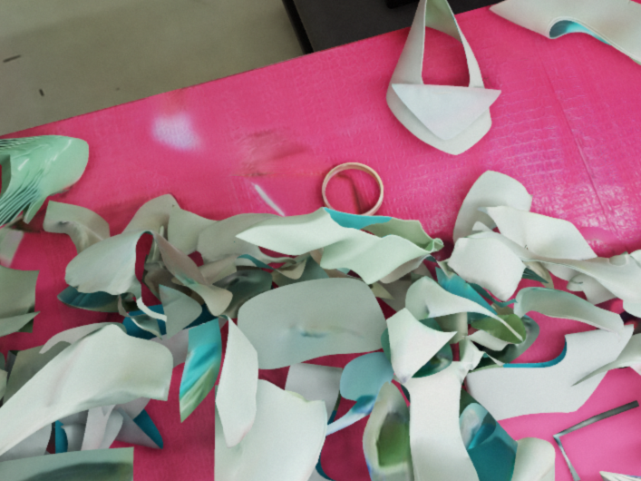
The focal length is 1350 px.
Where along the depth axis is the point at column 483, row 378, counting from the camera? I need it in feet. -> 5.7 ft
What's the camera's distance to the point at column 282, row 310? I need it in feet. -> 5.5 ft
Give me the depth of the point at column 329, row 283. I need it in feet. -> 5.6 ft
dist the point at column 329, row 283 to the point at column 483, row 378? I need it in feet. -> 0.8 ft
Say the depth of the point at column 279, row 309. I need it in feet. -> 5.5 ft
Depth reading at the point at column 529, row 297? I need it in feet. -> 5.6 ft
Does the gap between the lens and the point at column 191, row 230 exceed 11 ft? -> No
